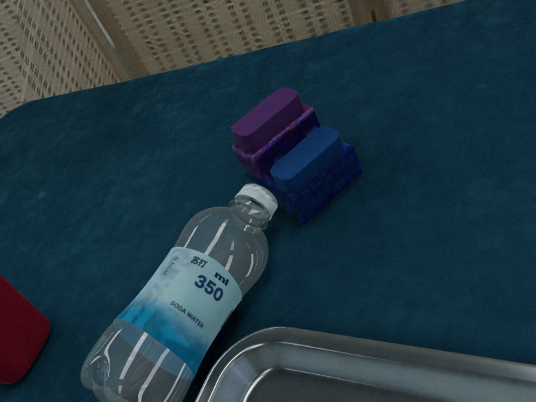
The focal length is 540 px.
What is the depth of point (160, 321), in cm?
30.7
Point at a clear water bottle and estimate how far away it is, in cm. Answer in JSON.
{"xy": [152, 368], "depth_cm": 29.3}
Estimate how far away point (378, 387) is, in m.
0.285
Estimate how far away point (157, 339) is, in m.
0.300
